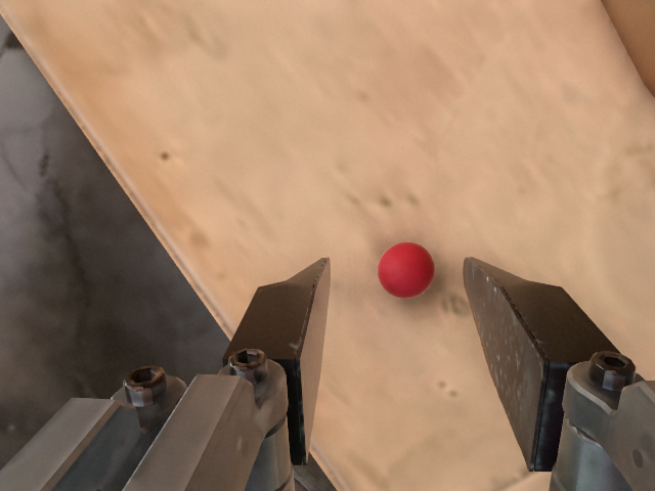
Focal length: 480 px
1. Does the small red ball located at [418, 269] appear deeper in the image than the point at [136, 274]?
No
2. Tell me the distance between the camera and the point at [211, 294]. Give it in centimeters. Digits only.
14.5
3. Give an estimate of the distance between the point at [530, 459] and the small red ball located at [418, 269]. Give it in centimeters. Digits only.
5.6
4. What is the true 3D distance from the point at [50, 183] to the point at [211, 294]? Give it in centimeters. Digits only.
16.9
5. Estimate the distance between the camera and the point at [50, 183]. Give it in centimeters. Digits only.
26.1
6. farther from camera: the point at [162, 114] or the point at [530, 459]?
point at [162, 114]
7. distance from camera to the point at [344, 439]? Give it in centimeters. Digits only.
14.9
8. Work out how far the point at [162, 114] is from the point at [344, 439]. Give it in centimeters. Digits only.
11.1
